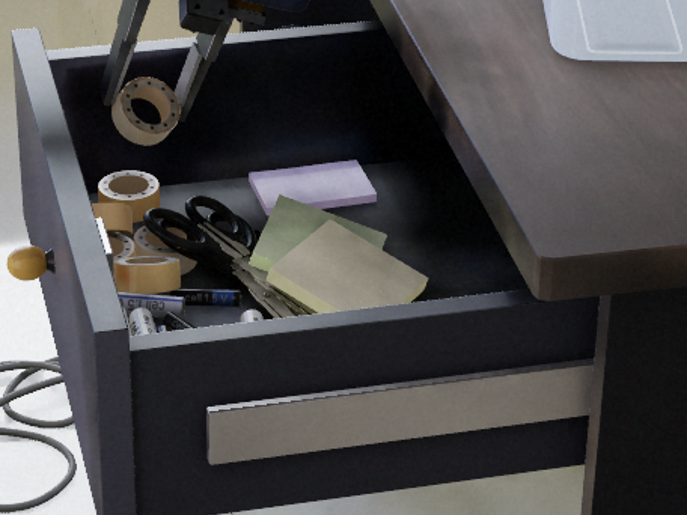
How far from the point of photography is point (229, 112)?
4.982 feet

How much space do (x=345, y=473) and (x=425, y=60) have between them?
0.853 ft

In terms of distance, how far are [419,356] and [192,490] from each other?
0.145 meters

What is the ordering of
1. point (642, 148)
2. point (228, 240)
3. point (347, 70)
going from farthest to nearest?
point (347, 70)
point (228, 240)
point (642, 148)

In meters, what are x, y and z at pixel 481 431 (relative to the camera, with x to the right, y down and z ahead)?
(0.077, 0.098, 1.257)

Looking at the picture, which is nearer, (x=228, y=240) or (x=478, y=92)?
(x=478, y=92)

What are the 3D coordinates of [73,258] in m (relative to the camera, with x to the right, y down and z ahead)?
(-0.148, 0.000, 1.224)

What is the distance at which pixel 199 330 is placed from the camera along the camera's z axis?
1.192 meters

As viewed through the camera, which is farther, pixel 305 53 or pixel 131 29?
pixel 305 53

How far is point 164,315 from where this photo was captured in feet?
4.517

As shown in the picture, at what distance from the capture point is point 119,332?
3.814ft

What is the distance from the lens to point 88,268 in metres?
1.213

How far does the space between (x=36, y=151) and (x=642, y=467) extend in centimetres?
41.8

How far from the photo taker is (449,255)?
1463 millimetres

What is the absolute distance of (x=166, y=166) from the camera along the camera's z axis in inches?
60.16

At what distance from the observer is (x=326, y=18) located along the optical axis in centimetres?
233.4

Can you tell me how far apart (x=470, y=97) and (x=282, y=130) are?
263mm
